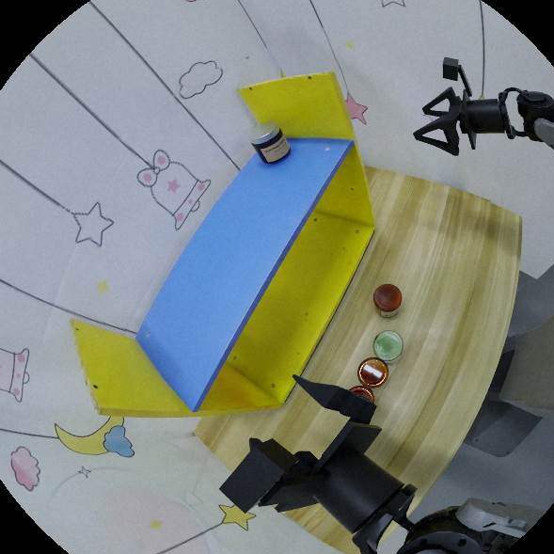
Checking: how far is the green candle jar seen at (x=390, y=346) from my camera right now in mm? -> 410 mm
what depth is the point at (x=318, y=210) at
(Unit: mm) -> 670 mm
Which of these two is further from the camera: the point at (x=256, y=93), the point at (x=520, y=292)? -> The point at (x=520, y=292)
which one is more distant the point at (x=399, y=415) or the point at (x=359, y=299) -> The point at (x=359, y=299)
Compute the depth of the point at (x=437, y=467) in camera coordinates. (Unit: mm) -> 297 mm
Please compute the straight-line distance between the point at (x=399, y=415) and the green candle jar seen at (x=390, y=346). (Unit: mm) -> 159 mm
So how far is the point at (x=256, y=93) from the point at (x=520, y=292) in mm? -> 1576 mm
